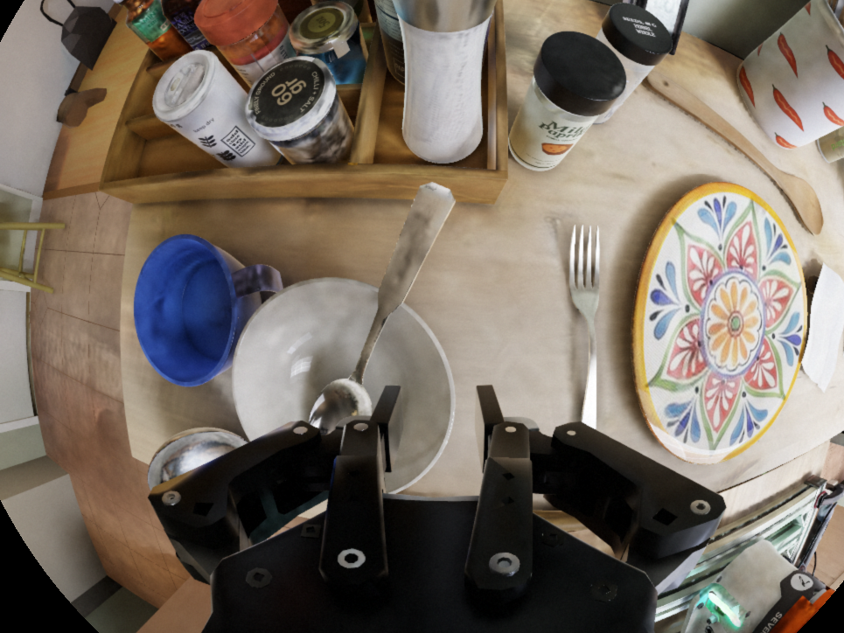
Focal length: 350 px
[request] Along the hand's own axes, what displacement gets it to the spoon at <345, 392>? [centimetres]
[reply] 6.2 cm left / 2.3 cm down / 6.1 cm forward
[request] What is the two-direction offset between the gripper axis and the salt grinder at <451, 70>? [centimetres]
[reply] 0.6 cm right / 15.7 cm up
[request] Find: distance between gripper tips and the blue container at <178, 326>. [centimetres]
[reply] 24.1 cm
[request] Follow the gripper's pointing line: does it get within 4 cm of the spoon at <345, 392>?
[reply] no
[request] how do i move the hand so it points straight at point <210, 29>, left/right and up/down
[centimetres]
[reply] 14.0 cm left / 20.6 cm up
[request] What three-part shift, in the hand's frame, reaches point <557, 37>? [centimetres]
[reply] 6.4 cm right / 18.6 cm up / 2.1 cm forward
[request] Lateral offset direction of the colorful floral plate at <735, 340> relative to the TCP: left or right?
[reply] right
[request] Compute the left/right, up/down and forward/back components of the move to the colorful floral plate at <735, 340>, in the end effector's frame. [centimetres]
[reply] 27.6 cm right / 1.3 cm down / 9.8 cm forward
